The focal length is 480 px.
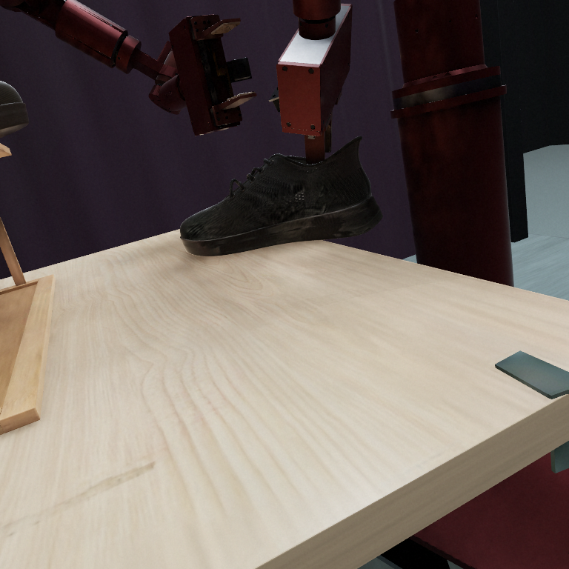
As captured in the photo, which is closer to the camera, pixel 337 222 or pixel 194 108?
pixel 337 222

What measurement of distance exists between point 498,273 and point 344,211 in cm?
24.3

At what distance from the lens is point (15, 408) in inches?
11.72

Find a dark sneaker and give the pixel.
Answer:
[333,207]

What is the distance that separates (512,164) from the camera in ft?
6.958

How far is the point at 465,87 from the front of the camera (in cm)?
56.7

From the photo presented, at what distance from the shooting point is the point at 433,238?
649 millimetres

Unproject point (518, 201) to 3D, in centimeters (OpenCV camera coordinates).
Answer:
(106.4, -37.6, 218.0)

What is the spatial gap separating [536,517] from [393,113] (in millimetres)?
519

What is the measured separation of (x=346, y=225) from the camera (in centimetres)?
56.7

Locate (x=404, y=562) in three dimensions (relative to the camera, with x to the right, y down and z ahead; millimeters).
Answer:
(153, 355, 610)

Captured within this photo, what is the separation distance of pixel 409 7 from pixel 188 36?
0.915 ft

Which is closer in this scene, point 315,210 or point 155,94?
point 315,210

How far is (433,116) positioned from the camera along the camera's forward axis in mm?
589

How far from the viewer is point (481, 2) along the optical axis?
6.514 ft

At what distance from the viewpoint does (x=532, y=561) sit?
1.641ft

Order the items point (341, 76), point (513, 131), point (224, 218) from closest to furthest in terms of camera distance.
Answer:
1. point (341, 76)
2. point (224, 218)
3. point (513, 131)

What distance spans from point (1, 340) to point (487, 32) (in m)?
2.207
